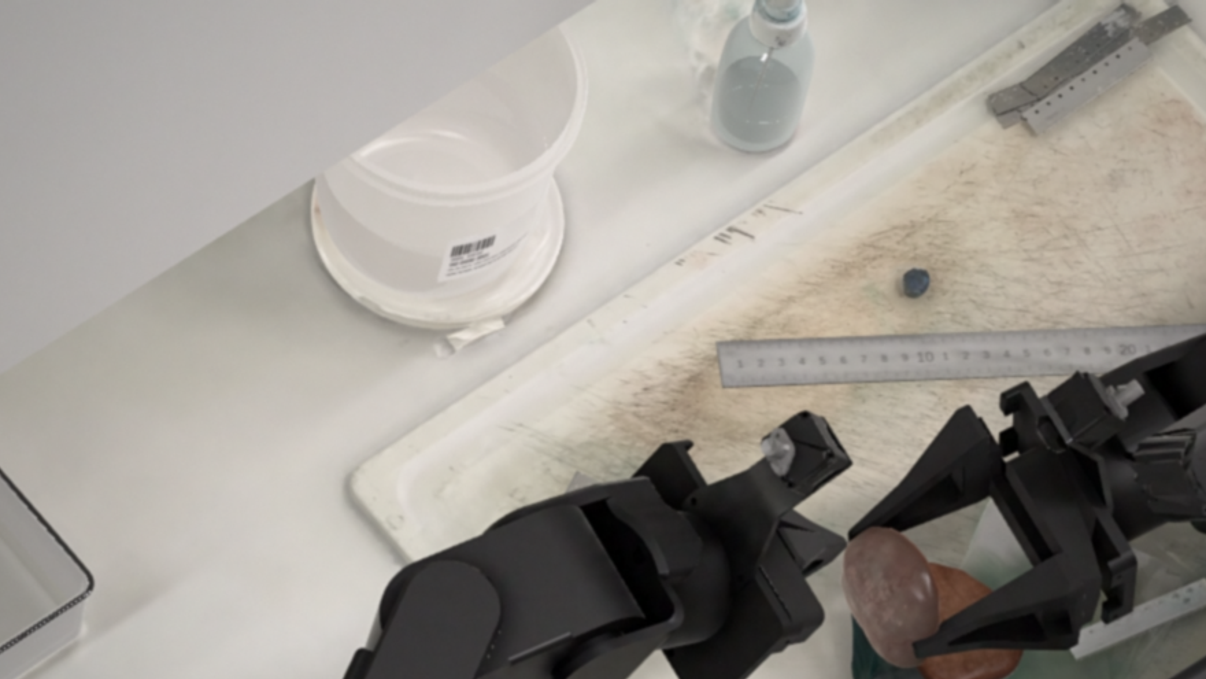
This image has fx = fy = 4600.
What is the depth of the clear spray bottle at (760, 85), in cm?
222.6
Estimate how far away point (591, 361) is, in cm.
216.9
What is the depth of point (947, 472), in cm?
206.2
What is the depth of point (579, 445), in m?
2.145
